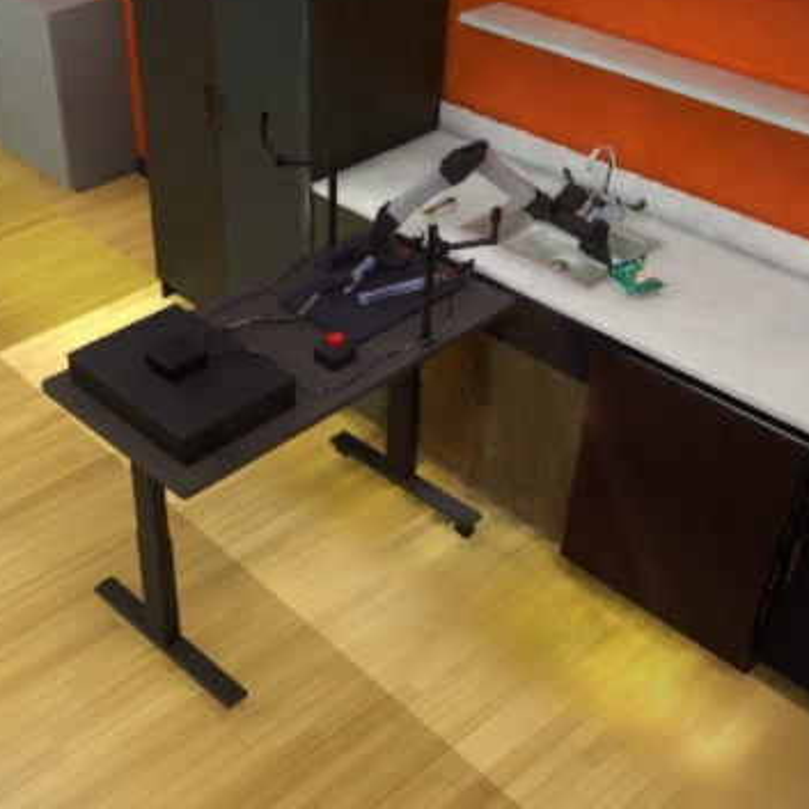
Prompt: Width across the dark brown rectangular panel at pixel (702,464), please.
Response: Approx. 2.0 feet

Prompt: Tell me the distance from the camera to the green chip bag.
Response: Approx. 10.9 feet

